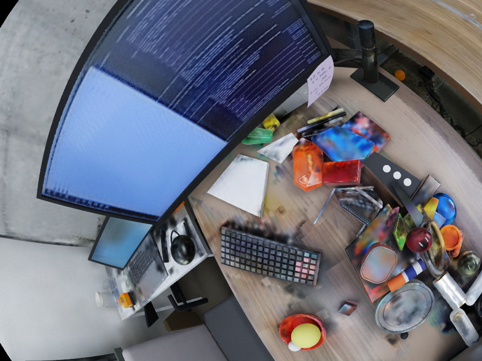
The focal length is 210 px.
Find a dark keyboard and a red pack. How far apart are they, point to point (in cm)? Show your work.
Dark keyboard: at (293, 264), depth ≈ 48.1 cm
Red pack: at (333, 172), depth ≈ 45.4 cm
Offset across the image ≈ 23.3 cm
Depth offset = 48.1 − 45.4 = 2.7 cm
Distance = √(offset across the image² + depth offset²) = √(23.3² + 2.7²) = 23.5 cm
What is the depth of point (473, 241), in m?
0.307
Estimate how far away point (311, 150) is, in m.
0.497
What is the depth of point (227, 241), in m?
0.586
